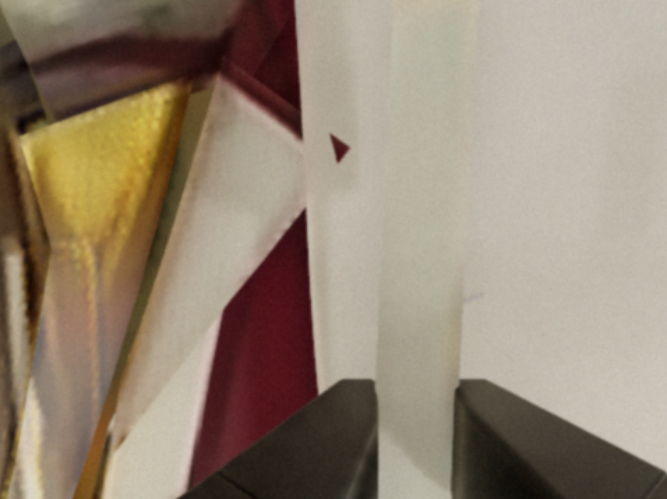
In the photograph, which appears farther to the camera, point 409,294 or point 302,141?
point 302,141

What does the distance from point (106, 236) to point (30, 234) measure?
1.4cm

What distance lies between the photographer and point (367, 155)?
0.126m

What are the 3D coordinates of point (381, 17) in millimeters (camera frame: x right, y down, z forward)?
(7, -33, 122)

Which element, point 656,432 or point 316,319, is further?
point 656,432

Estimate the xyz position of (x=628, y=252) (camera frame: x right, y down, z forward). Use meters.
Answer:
(0.052, 0.001, 0.149)

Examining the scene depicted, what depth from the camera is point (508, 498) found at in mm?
70

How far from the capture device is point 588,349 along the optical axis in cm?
15.2

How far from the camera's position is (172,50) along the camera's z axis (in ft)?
0.389

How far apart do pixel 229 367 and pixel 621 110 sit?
76mm

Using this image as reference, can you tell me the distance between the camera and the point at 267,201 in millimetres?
124

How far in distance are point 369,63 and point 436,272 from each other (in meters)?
0.045

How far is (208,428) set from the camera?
13.8cm

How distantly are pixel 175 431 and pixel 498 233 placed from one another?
0.060 m

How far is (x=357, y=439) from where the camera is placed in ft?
0.240

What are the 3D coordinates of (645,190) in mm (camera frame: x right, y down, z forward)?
(54, -10, 147)

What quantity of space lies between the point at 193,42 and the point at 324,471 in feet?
0.239

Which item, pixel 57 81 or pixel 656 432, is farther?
pixel 656 432

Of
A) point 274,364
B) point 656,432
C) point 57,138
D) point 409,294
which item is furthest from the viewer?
point 656,432

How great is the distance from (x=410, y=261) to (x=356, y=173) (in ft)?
0.132

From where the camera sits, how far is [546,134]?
0.449 ft

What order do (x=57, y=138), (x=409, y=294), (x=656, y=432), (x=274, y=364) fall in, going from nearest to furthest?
(x=409, y=294) < (x=57, y=138) < (x=274, y=364) < (x=656, y=432)

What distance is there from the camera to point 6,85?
0.122 m
